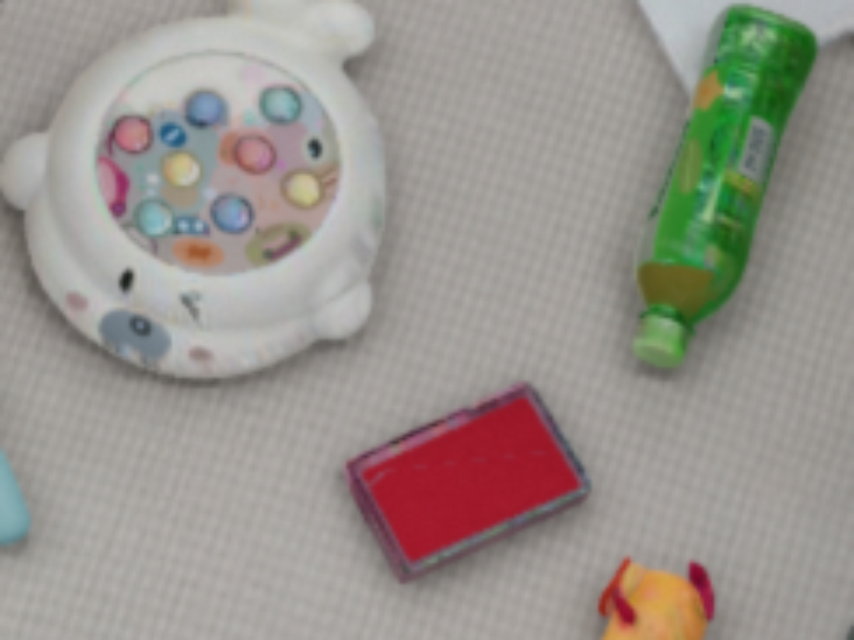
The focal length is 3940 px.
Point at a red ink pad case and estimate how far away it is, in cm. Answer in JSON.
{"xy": [432, 491], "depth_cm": 226.4}
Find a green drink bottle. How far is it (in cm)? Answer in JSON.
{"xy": [743, 54], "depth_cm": 230.6}
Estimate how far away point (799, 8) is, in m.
2.385
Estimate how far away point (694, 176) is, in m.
2.286
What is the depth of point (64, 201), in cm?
230.5
